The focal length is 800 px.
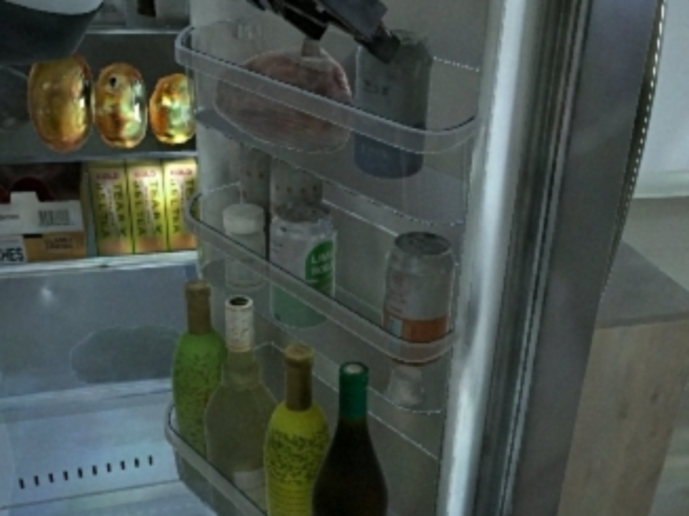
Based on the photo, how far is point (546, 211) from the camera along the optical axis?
0.631 m

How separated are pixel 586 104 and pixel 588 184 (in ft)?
0.242

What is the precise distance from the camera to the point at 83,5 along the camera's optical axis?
42.0 centimetres

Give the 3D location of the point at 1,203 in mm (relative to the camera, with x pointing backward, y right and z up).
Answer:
(-1214, -497, 79)

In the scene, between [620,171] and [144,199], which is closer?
[620,171]

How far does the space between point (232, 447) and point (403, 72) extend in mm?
453

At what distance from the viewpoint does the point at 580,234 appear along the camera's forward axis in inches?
26.49

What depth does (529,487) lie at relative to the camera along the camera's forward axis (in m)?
0.783

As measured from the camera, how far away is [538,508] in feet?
2.673

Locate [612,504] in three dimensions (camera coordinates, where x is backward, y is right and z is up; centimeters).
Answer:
(-158.5, 54.2, -50.0)

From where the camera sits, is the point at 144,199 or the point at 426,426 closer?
the point at 426,426

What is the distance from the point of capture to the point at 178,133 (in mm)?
1176

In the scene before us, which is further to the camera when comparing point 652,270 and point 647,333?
point 652,270

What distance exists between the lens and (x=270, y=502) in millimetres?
849

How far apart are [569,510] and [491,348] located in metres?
1.004

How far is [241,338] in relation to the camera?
2.814 feet

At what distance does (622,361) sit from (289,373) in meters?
0.840
